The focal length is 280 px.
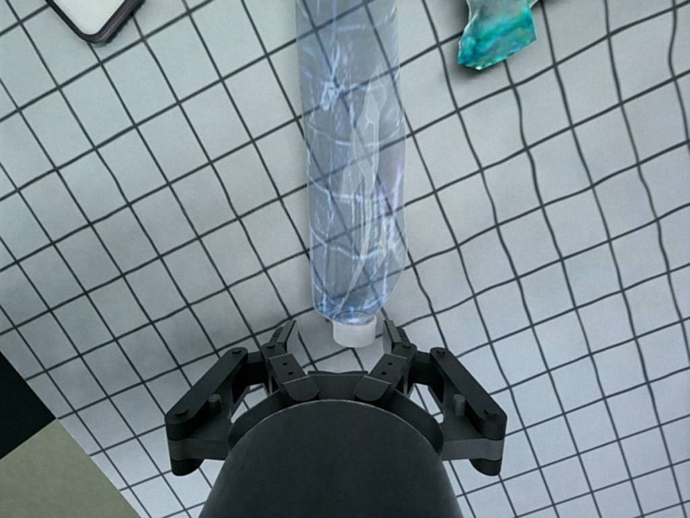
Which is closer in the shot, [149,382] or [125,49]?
[125,49]

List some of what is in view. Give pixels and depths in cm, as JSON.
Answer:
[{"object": "clear plastic bottle", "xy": [370, 125], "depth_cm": 17.7}]

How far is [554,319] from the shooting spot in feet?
0.80

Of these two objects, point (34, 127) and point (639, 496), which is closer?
point (34, 127)

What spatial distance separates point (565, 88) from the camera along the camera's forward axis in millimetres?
208

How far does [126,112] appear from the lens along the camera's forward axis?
8.54 inches

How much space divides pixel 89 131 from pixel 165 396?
234mm

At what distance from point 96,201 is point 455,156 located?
11.39 inches

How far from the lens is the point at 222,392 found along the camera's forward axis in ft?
0.44

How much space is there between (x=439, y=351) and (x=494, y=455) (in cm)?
5.4

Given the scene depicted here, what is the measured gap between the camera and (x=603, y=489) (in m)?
0.28

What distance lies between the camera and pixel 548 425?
0.864 ft

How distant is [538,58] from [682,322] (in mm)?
252

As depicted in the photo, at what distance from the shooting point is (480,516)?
28.5 cm

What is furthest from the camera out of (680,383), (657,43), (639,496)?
(639,496)

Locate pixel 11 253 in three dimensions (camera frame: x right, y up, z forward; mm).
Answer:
(-283, 5, 240)

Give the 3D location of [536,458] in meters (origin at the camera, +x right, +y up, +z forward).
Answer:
(0.183, -0.192, 0.271)

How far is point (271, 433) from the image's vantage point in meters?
0.08
